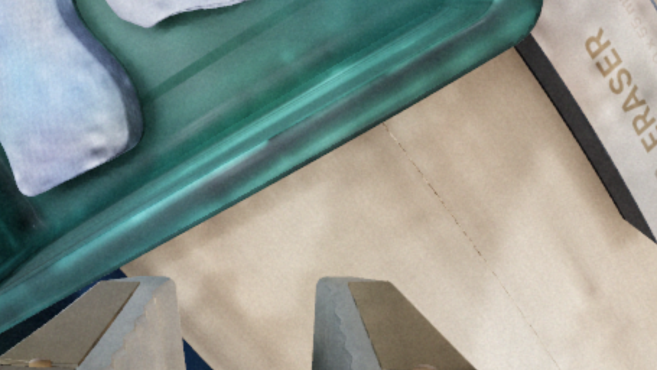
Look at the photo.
Prompt: Does the extended centerline of the gripper come within 2in of the kitchen sponge at pixel (3, 70)? Yes or no?
Response: no

Prompt: Which way and how far, horizontally and vertically, to line the fingers up with the rectangular block at pixel (646, 87)? (Unit: inches) Roughly is fine. Count right and up as positive.
Response: [6, 2]

Prompt: How far ahead of the fingertips is the rectangular block at pixel (646, 87), measured along the gripper's pointing direction? (Unit: inches) Roughly is fine.
Response: 3

Prompt: how far till the fingertips are even with the kitchen sponge at pixel (3, 70)
(Unit: inches) Roughly is fine.
Response: 5

